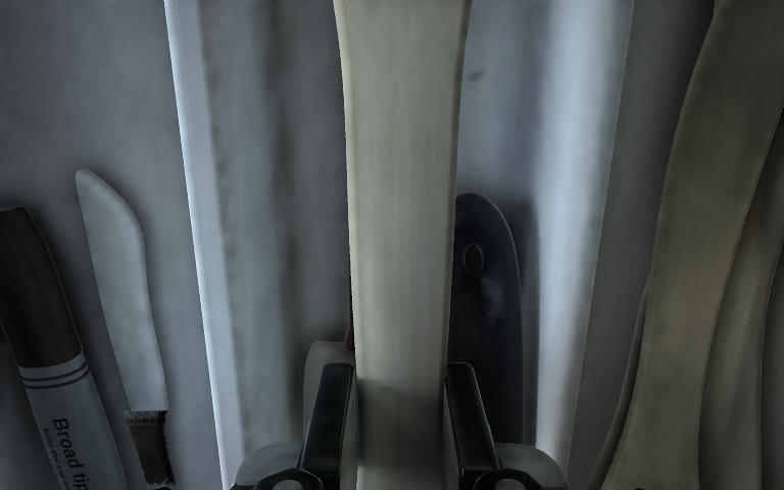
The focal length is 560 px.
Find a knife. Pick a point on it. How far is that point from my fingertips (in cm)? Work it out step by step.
Where the fingertips would meet: pixel (396, 398), depth ≈ 13.6 cm
Knife: pixel (123, 262), depth ≈ 17.9 cm
Ahead = object depth − fingertip depth = 17.9 − 13.6 = 4.3 cm
Right of the fingertips ≈ -8.7 cm
Down from the fingertips ≈ -3.1 cm
Straight-line distance = √(ahead² + right² + down²) = √(4.3² + (-8.7)² + (-3.1)²) = 10.2 cm
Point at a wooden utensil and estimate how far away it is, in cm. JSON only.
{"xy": [752, 91], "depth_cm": 14.4}
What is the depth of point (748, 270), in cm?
15.6
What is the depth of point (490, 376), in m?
0.169
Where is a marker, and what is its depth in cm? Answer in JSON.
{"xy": [76, 402], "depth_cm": 19.3}
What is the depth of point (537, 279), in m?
0.172
